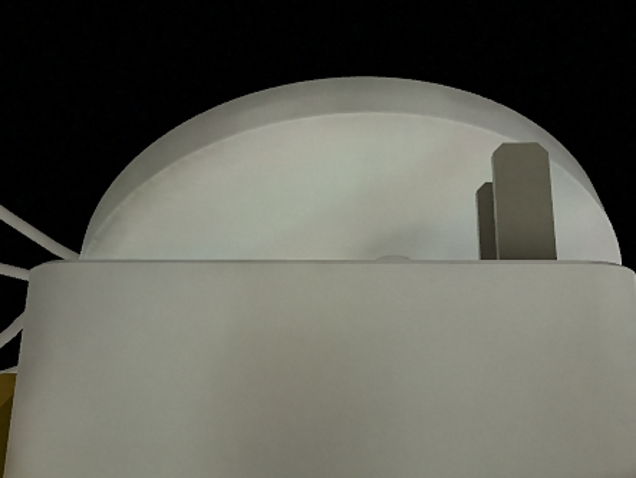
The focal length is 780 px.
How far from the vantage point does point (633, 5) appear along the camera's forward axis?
0.562ft

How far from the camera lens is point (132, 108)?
183 millimetres

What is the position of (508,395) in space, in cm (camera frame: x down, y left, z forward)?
(1.5, -1.8, 7.5)

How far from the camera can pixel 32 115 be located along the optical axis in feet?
0.601

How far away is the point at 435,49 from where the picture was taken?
176mm

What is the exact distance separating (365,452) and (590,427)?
2.1 cm

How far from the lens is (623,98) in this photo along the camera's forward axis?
0.189 metres

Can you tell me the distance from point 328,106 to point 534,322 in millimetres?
102

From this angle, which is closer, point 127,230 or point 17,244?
point 127,230

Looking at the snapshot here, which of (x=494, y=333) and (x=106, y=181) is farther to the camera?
(x=106, y=181)

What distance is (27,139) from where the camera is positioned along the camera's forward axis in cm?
18.8

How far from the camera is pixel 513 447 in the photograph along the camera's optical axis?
7.4 cm

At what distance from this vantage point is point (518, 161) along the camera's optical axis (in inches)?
3.54

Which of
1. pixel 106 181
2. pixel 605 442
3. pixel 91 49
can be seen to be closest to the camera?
pixel 605 442

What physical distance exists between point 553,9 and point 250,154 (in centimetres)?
7.4

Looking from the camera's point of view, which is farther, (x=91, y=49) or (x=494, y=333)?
(x=91, y=49)

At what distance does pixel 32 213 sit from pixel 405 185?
0.098m

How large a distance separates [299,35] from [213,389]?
0.113m

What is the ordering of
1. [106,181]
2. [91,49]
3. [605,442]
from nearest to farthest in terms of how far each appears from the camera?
[605,442] < [91,49] < [106,181]

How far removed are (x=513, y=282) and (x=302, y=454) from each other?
1.05 inches

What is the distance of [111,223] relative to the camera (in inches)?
7.35

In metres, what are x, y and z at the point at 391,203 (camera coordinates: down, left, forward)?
(-0.009, -0.017, 0.187)

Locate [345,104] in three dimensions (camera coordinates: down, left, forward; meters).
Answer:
(-0.029, -0.006, 0.170)
